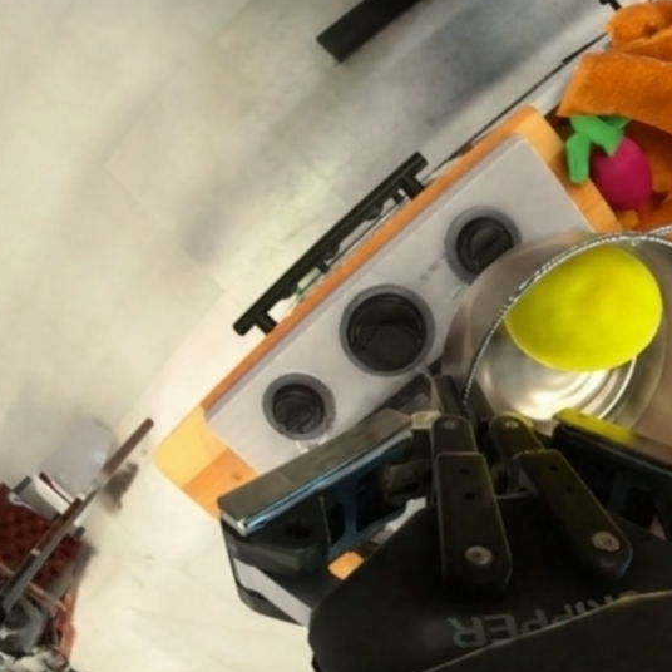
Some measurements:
The magenta vegetable toy @ 607,169 sits 0.25 meters from the camera.
The distance from the camera to the stove knob @ 375,335 is 0.25 meters.
Of the spot at 31,492 and the spot at 291,344, the more remote from the camera is the spot at 31,492.
